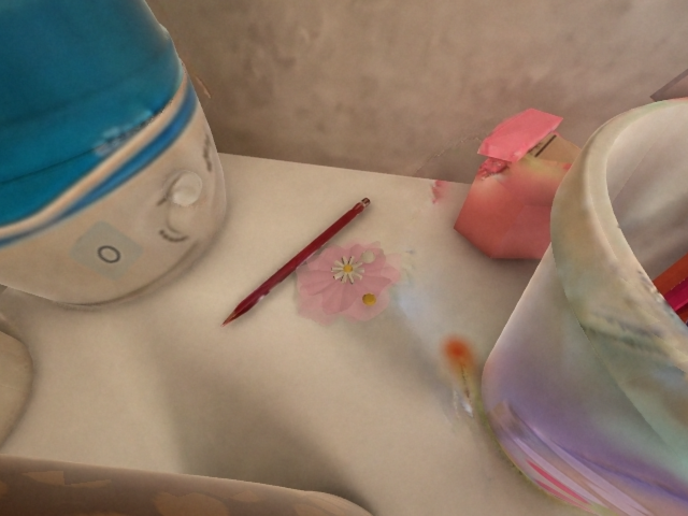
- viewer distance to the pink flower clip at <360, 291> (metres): 0.22
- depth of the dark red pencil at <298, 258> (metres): 0.24
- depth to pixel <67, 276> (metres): 0.18
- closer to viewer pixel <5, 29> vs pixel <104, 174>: pixel <5, 29>
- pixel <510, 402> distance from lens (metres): 0.14
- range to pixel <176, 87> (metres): 0.19
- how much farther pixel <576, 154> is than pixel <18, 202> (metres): 0.10
